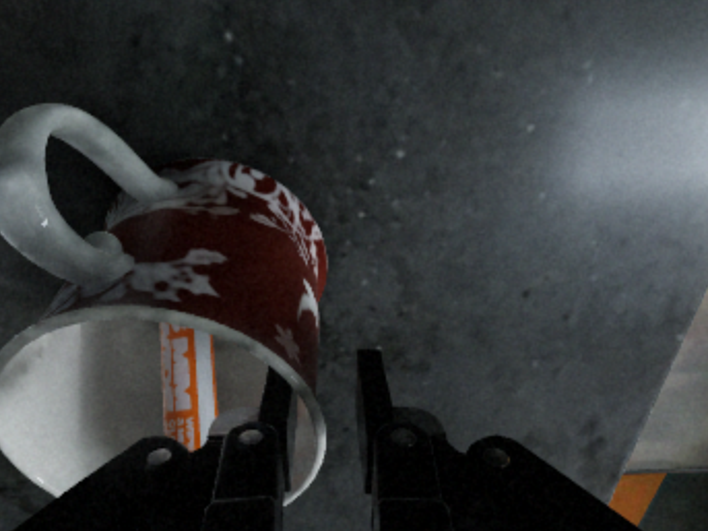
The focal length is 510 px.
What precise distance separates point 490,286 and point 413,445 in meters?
0.133

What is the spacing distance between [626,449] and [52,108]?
0.317 meters

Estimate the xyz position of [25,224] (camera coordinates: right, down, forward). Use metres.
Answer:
(-0.069, -0.008, 0.104)

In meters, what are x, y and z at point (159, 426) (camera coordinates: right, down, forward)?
(-0.074, 0.061, 0.185)

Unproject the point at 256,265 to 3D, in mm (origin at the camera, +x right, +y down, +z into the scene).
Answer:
(-29, 1, 149)

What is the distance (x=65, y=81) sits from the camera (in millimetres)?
173

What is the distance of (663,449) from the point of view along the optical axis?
5.498 ft

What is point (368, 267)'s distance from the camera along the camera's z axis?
0.219 meters

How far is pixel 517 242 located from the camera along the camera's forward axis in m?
0.216

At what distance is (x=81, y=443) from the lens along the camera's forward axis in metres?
0.159

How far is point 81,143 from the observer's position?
0.139 m

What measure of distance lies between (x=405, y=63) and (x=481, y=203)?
6.2 cm

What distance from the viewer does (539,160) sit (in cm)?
19.7

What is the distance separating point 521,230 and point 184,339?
0.138 meters

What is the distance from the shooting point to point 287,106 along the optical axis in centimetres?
18.2

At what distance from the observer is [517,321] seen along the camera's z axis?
0.238 meters
